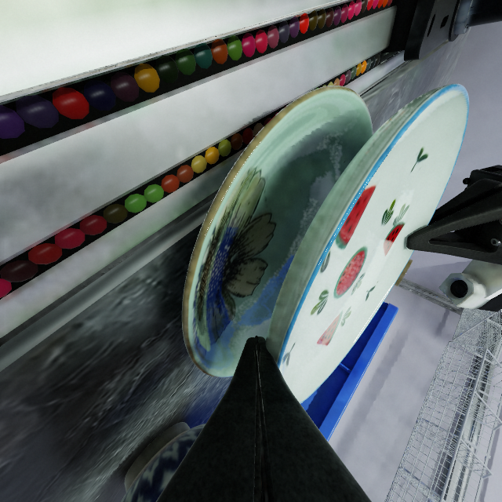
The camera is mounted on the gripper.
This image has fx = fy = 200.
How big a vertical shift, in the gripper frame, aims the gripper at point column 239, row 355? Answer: Down: 0.052 metres
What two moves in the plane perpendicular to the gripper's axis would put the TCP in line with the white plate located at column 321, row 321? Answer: Right: 0.050 metres / down: 0.023 metres
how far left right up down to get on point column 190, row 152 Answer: Left: 0.026 metres / up: 0.083 metres
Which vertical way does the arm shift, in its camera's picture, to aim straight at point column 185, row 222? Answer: Up
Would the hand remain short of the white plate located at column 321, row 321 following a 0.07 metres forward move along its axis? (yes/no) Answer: No
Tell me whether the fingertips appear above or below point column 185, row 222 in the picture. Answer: Below
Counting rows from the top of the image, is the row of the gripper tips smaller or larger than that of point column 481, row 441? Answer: Smaller
